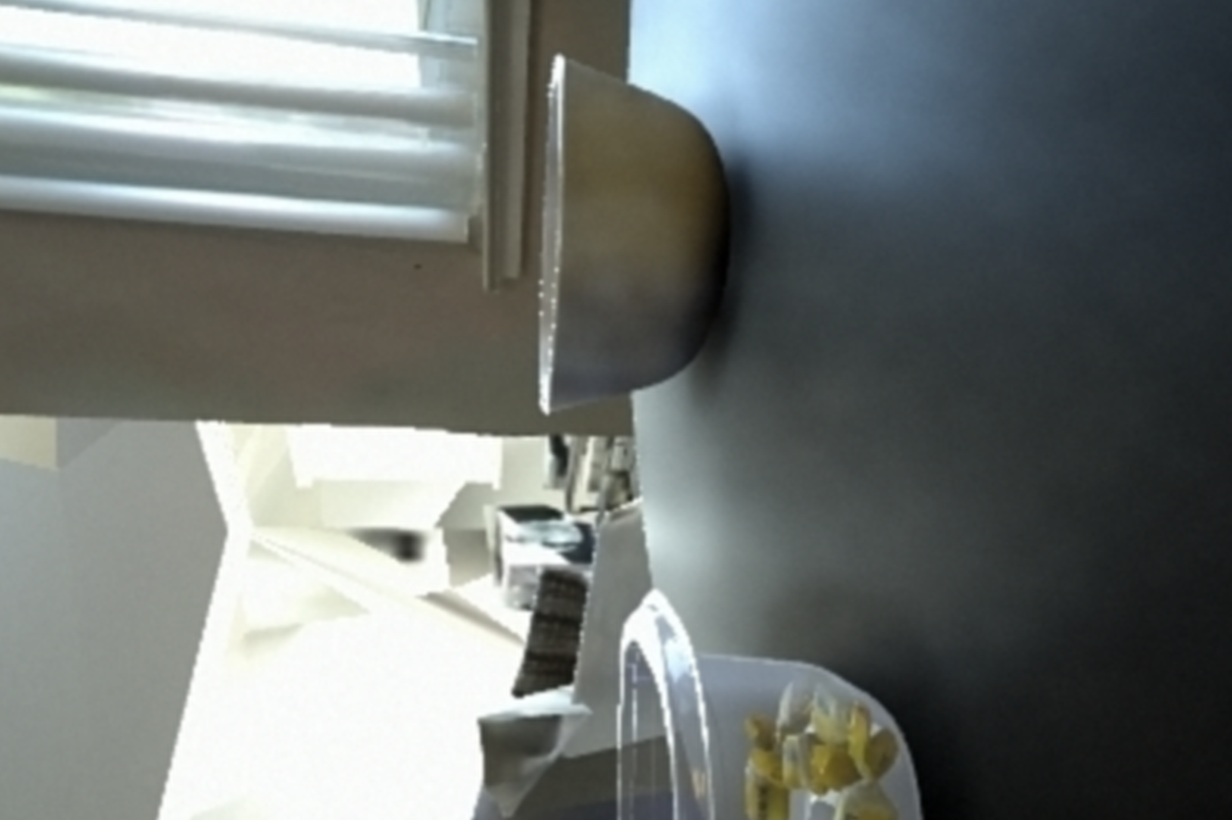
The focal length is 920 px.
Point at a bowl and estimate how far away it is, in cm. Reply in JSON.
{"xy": [612, 204], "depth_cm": 36.1}
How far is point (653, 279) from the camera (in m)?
0.38
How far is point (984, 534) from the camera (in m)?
0.20
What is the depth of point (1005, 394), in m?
0.19
